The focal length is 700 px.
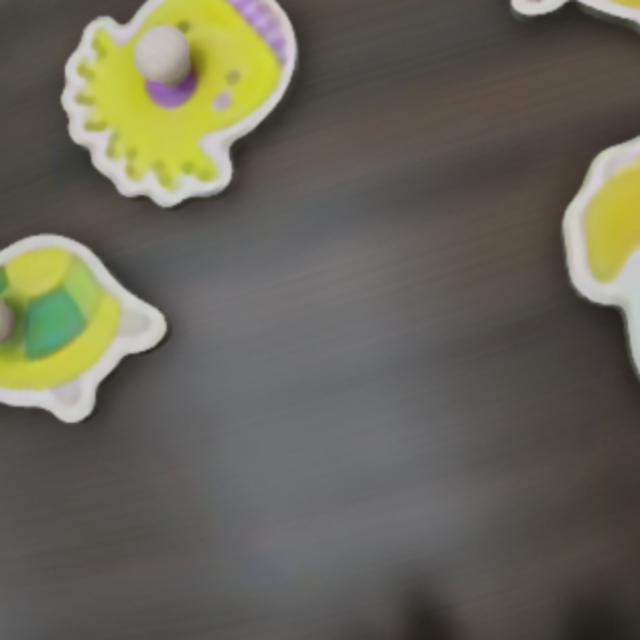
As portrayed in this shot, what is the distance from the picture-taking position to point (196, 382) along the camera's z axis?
14.4 cm

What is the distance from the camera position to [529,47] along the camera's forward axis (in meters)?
0.139

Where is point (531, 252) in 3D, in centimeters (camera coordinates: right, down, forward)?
(4.2, -1.3, 13.4)

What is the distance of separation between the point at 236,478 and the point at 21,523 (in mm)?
55

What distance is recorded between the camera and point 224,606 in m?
0.137

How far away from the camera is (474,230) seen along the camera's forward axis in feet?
0.449

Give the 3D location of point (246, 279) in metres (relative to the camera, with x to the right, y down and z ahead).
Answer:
(-0.015, -0.008, 0.145)

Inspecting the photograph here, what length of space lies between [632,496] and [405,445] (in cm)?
4.6

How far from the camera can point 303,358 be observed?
140 millimetres

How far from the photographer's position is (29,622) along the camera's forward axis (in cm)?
14.5

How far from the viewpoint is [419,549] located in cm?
13.1

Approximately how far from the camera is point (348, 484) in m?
0.136

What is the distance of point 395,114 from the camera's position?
14.3 centimetres

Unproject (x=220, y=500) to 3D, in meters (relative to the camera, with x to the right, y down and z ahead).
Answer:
(-0.021, 0.037, 0.140)
